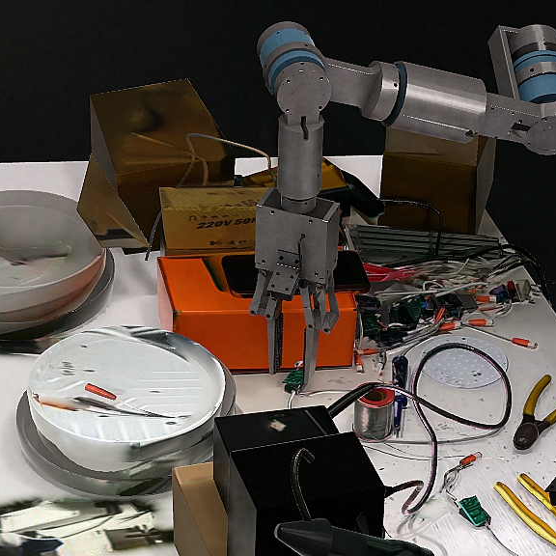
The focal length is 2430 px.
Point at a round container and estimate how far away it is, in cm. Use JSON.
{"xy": [99, 417], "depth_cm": 254.2}
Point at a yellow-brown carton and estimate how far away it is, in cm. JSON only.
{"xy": [227, 225], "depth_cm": 281.9}
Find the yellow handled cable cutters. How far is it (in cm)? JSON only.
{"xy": [521, 443], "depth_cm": 263.9}
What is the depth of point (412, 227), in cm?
301.1
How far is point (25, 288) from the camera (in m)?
2.764
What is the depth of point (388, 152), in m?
2.966
